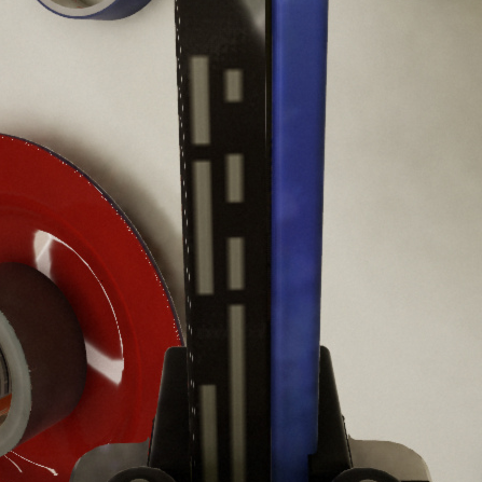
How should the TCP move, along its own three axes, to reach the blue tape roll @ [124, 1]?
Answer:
To get to the blue tape roll @ [124, 1]: 5.6 cm to the left, 5.4 cm up and 24.5 cm forward.
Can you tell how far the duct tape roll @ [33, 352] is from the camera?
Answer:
Estimated at 40.3 cm.
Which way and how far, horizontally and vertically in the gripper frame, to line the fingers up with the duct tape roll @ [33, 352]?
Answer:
The in-plane displacement from the gripper axis to the duct tape roll @ [33, 352] amounts to 10.8 cm to the left and 12.7 cm down.
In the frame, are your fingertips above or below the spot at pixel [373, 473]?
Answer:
In the frame, the fingertips are above the spot at pixel [373, 473].
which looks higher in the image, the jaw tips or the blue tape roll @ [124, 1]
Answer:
The blue tape roll @ [124, 1] is higher in the image.
